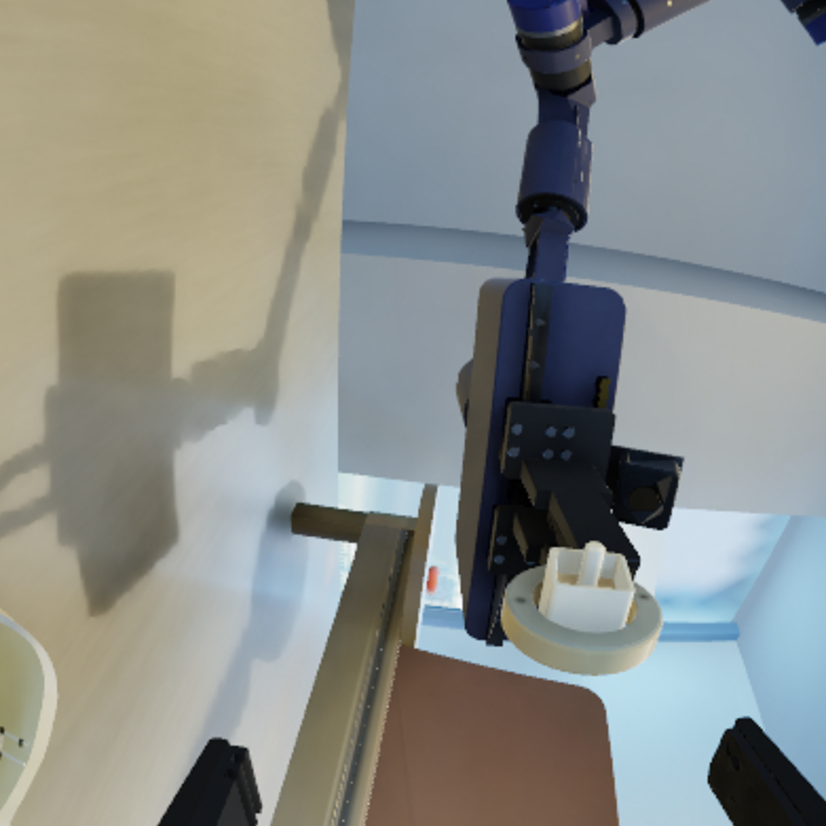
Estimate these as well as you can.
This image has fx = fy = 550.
For this image, determine the depth of the white tape hub insert. Give it in cm.
around 12.1 cm
Which side would I find the white tape hub insert on relative to my fingers, left or right?
right
Measured only along the gripper's pointing direction, how far away from the fingertips is the surface at 70,410? Give it in cm.
around 13.5 cm
